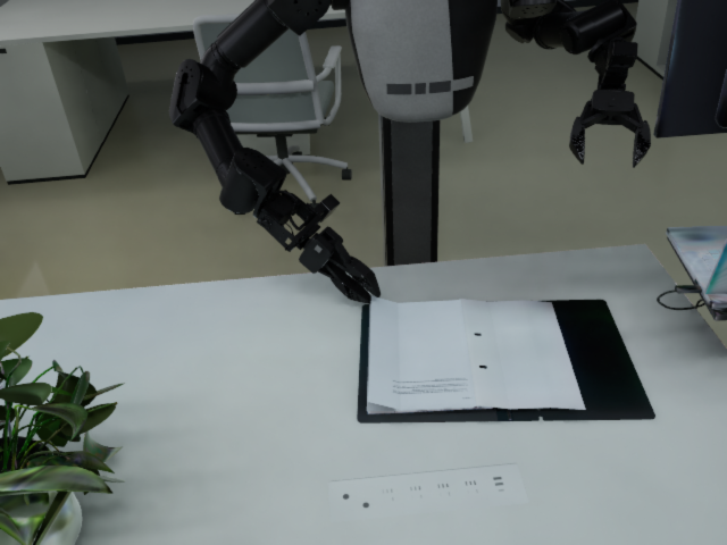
farther object (the surface at (451,112) | the paper folder at pixel (426,371)) = surface at (451,112)
3D dist the green plant at pixel (28,508) to the surface at (105,443) (cm) = 33
more distant of the green plant at pixel (28,508) / the surface at (549,505) = surface at (549,505)
the surface at (252,387) distance from viewpoint (cm) = 127
